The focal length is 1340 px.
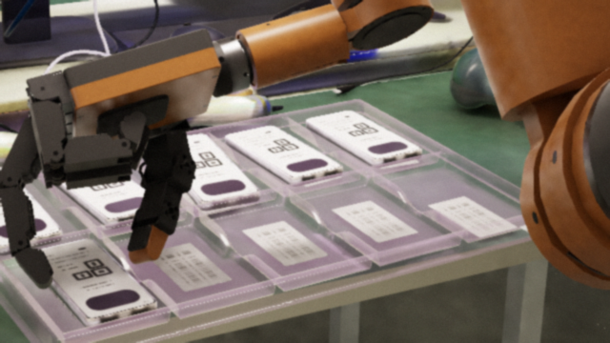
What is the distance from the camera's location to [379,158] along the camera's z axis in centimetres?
136.9

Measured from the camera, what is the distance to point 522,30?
0.835 metres

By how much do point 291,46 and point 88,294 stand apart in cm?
26.2

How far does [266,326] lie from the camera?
256.8cm

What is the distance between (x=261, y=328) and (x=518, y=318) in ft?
2.494

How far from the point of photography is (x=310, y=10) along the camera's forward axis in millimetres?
1115

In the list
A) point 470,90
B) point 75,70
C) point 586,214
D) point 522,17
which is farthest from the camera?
point 470,90

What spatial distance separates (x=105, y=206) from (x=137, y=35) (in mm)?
447

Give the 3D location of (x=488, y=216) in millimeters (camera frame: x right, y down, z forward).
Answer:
(174, 43, 1266)

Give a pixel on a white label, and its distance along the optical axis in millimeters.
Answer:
[368, 218], 1257 millimeters

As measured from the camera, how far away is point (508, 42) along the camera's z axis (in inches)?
33.16

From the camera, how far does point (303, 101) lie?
156.9 centimetres

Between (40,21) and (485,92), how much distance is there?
1.742 feet

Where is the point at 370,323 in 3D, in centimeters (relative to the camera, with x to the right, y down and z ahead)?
(12.6, 29.4, 258.5)

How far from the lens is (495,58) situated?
0.855m

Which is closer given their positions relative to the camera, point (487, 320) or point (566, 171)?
point (566, 171)

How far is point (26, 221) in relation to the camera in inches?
41.27

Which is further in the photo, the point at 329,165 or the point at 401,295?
the point at 401,295
